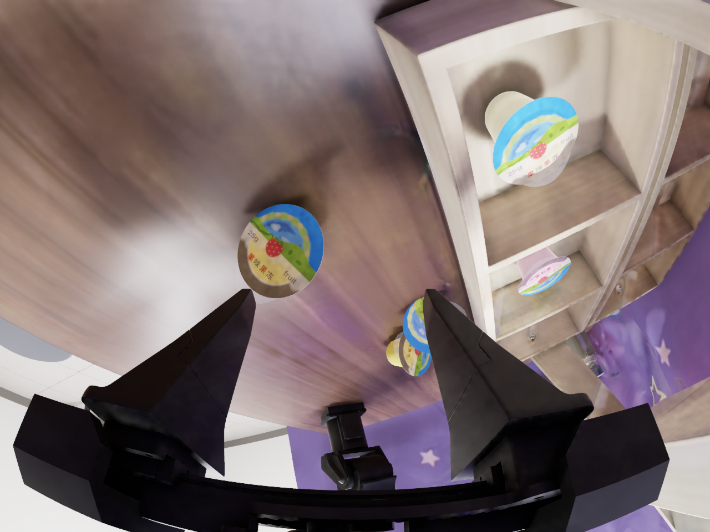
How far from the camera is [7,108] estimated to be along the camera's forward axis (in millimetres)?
86

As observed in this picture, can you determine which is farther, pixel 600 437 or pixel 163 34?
pixel 163 34

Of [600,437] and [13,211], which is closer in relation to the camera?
[600,437]

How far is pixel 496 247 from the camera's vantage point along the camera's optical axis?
0.19m

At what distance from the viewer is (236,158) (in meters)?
0.15

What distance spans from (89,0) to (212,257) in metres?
0.16

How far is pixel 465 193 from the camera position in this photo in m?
0.13

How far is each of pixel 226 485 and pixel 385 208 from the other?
0.537ft

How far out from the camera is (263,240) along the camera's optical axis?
0.17 metres

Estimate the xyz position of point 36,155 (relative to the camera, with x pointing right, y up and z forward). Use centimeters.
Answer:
(-15.4, 5.3, 11.0)

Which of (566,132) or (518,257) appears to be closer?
(566,132)

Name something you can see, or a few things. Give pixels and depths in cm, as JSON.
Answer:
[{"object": "pink jelly cup", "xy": [543, 266], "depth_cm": 22.7}, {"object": "yellow jelly cup", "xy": [273, 240], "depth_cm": 17.3}]

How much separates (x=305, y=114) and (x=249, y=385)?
322mm

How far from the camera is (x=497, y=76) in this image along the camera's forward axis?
138 mm

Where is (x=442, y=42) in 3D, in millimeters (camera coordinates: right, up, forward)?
(26, 65, 84)

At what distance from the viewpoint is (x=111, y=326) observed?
22.6cm

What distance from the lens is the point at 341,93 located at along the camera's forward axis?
13.8 centimetres
